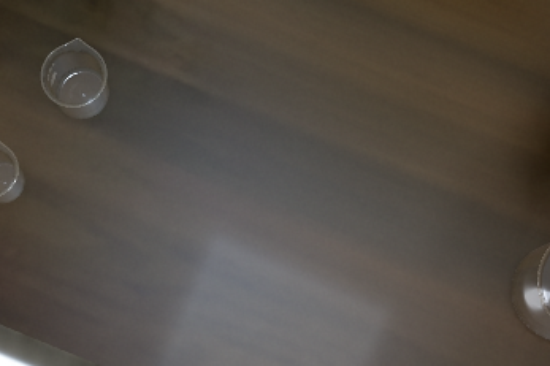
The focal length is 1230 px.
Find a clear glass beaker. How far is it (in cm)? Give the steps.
Pixel: (65, 70)
Edge pixels: (54, 102), (101, 56)
Size in the image = sqrt((101 - 54)^2 + (102 - 56)^2) = 66 px
Real size ≈ 5.9 cm
Depth = focal length * real size / size in the image = 1230 * 5.9 / 66 = 110.0 cm
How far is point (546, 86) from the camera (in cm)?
114.6
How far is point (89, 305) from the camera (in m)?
1.12
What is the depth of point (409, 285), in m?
1.11
